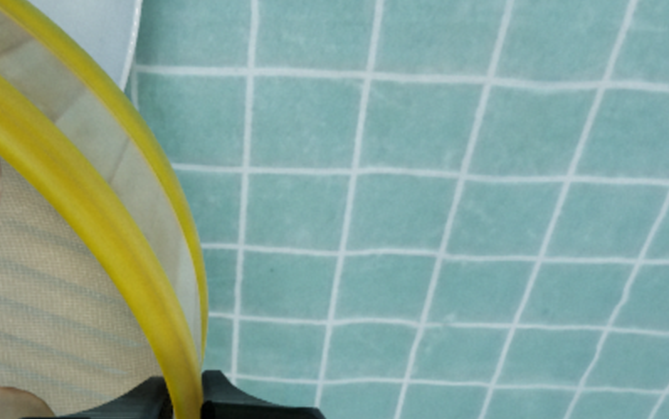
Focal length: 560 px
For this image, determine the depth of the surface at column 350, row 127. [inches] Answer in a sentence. Its depth is about 10 inches.
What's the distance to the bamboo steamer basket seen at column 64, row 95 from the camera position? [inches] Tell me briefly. Around 5 inches.
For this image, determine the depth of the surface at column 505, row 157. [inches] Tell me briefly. Approximately 10 inches.
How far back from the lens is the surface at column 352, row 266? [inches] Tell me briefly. Looks like 11 inches.
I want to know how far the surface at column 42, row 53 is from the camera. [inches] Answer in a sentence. The depth is 6 inches.
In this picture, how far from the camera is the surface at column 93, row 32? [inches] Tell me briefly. Close to 8 inches.
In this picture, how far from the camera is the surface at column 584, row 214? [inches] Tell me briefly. Estimated at 11 inches.
